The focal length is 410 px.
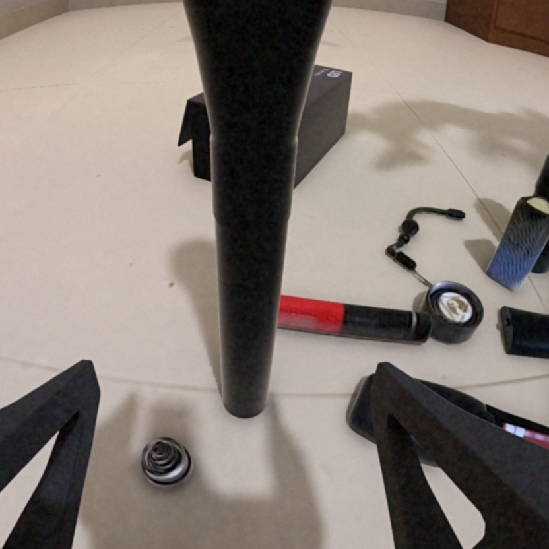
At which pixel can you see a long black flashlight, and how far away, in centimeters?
[274,14], 8.2 centimeters

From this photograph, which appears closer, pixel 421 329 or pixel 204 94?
pixel 204 94

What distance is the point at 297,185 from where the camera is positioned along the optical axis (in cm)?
42.9

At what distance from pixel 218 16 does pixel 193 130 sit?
12.81 inches

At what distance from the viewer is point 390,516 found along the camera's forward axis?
9.3 cm

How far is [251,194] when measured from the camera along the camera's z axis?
126 millimetres

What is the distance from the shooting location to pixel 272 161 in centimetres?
11.9

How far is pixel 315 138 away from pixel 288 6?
0.360 metres

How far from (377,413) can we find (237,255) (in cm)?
7.3

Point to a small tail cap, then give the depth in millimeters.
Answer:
(166,460), 189 millimeters

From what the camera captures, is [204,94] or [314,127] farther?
[314,127]

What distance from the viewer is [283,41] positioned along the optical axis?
0.292 ft

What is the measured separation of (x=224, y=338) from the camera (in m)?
0.187

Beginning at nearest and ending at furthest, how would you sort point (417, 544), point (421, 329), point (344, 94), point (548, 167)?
point (417, 544) → point (421, 329) → point (548, 167) → point (344, 94)

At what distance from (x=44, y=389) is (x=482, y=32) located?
196.8 cm

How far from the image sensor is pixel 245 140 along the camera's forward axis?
0.112 meters

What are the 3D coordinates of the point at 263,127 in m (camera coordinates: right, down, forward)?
(-0.003, -0.041, 0.109)

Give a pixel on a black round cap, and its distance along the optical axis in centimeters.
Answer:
(445, 309), 28.5 centimeters

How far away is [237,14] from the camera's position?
82 mm

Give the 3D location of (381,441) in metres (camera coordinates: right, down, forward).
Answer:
(0.030, 0.046, 0.103)
